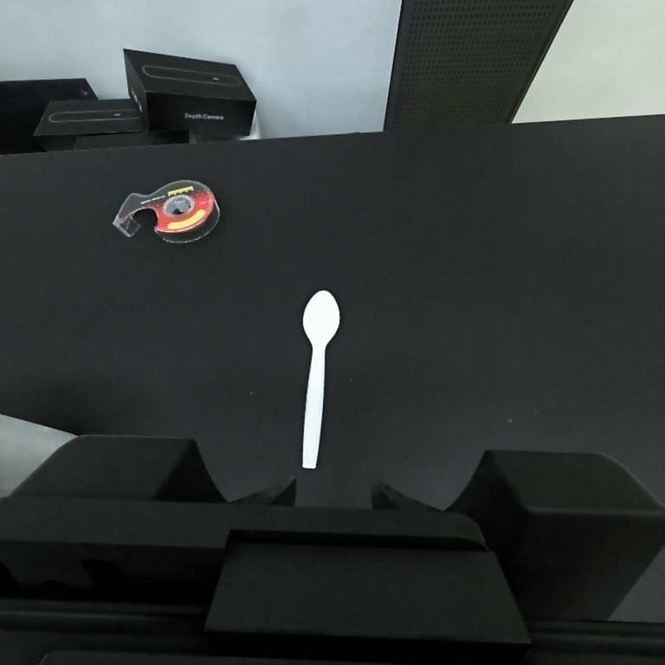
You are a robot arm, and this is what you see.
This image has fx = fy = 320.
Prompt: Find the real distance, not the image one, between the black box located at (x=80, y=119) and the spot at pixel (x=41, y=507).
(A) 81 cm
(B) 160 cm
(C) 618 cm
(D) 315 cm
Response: (A) 81 cm

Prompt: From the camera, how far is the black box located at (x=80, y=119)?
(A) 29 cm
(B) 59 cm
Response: (B) 59 cm

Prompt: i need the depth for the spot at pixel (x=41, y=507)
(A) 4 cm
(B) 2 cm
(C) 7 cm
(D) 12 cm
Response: (A) 4 cm

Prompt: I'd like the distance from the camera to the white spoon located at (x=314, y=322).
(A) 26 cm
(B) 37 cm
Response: (A) 26 cm

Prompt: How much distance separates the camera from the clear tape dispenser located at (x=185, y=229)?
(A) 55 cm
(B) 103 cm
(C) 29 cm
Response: (C) 29 cm

